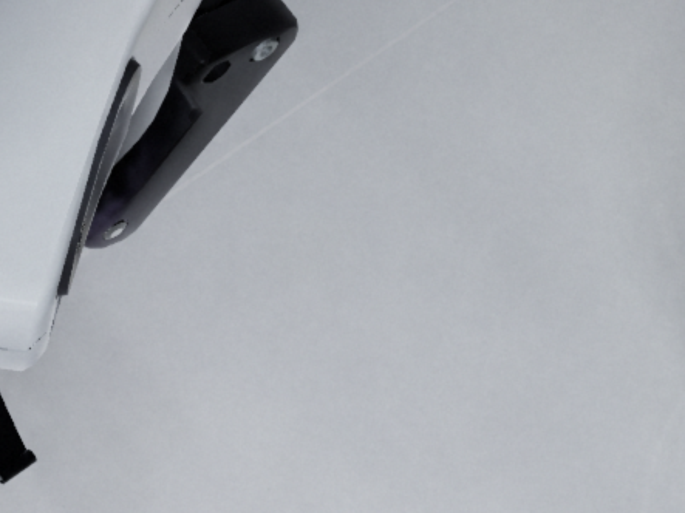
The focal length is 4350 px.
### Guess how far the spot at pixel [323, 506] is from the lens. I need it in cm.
92.9cm

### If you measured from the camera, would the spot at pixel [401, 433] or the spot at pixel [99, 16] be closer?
The spot at pixel [99, 16]

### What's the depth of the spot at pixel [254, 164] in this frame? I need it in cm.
96.6cm

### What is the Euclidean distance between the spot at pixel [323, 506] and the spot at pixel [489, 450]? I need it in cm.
3.9cm

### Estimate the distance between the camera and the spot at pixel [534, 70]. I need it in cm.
98.8cm

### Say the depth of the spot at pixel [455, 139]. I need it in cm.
97.6cm

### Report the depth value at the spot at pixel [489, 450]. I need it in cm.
94.1cm

